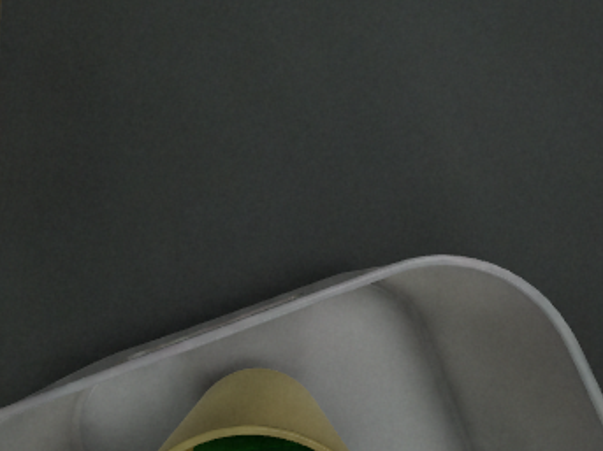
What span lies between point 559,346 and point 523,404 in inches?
1.63

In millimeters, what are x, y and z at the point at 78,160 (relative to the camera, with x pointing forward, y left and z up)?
(211, 117, 35)

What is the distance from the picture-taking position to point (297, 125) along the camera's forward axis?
0.223m

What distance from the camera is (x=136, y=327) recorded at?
0.695 feet

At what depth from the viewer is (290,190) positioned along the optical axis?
0.222 meters

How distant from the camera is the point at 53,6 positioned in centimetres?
21.2

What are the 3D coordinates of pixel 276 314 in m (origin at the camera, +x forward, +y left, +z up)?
(0.126, 0.008, -0.025)

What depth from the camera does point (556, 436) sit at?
0.516 feet

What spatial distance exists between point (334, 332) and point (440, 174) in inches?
3.84

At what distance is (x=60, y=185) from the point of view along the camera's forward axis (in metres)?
0.210

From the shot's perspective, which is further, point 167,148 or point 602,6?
point 602,6

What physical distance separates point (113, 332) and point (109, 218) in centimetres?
5.7

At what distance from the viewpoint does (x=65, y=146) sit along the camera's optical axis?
0.211 meters

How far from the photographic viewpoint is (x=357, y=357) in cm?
22.0

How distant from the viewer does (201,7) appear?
220 millimetres

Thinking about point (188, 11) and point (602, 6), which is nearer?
point (188, 11)

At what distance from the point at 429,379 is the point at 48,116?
23.6cm

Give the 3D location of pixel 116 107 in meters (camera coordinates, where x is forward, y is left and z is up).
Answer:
(0.214, 0.098, 0.063)

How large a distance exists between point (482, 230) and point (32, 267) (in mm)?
230

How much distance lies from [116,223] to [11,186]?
5.9 centimetres
